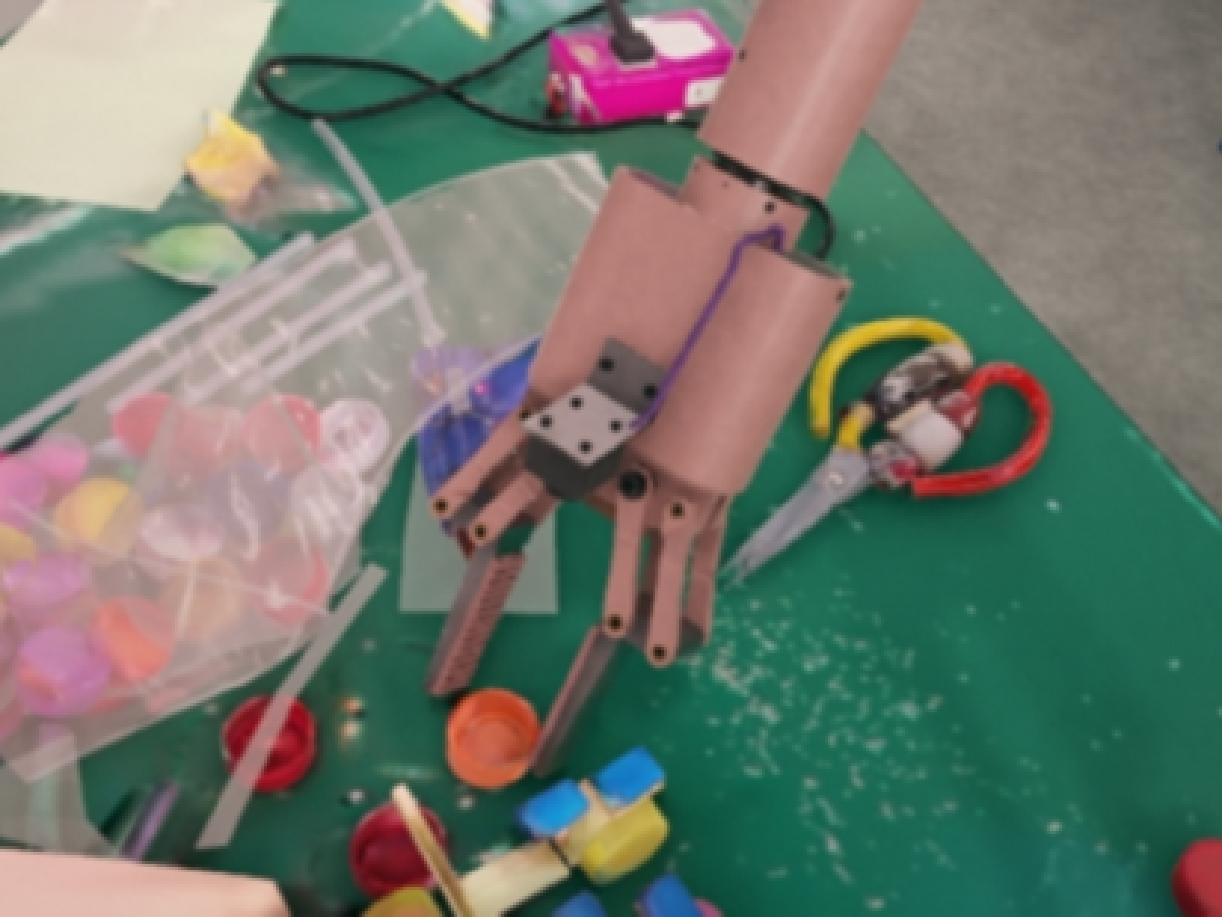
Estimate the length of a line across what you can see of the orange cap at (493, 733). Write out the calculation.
Actual size ≈ 3.5 cm
Opposite edges: (493, 691), (493, 785)
Size in the image = 785 − 691 = 94 px
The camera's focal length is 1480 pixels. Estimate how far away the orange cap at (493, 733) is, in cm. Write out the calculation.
Depth = focal length × actual size / size in the image = 1480 × 3.5 / 94 = 55.1 cm
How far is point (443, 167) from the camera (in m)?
0.794
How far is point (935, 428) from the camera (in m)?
0.673
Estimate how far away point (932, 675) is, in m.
0.597
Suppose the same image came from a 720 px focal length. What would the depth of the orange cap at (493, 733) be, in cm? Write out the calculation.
Depth = focal length × actual size / size in the image = 720 × 3.5 / 94 = 26.8 cm
